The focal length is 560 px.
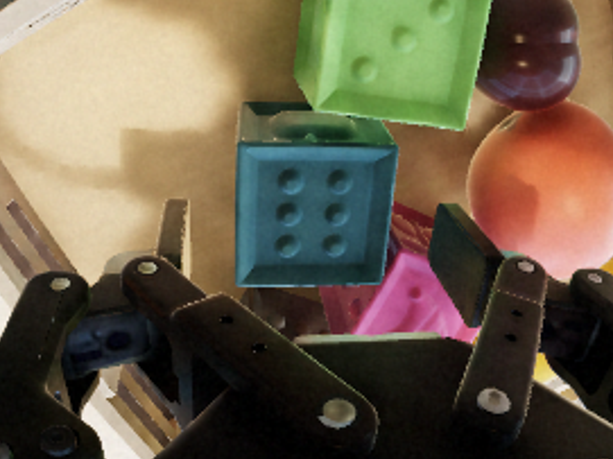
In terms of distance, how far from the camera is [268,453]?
3.01 inches

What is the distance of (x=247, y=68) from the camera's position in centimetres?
21.6

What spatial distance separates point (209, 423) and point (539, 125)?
0.564 feet

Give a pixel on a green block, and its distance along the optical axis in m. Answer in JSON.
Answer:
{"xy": [369, 55], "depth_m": 0.170}

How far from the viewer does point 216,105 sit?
22.1 cm

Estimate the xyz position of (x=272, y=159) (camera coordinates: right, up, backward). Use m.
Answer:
(-0.011, 0.023, -0.182)

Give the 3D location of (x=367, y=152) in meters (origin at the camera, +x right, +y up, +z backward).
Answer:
(0.020, 0.025, -0.183)

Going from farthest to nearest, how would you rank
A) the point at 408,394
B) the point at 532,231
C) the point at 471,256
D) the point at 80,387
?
1. the point at 532,231
2. the point at 471,256
3. the point at 80,387
4. the point at 408,394

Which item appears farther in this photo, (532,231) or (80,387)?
(532,231)

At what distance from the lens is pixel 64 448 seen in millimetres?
68

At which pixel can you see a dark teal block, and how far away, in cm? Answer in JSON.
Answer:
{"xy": [315, 213], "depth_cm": 19.4}

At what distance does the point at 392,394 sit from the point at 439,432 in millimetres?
11

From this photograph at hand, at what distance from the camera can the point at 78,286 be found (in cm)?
10.7

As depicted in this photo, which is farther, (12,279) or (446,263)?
(12,279)

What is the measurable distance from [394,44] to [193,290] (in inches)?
4.17

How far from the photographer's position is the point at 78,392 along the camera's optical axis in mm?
110

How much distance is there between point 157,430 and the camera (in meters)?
0.26

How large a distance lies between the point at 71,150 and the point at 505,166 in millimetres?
176

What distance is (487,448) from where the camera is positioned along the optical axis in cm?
7.9
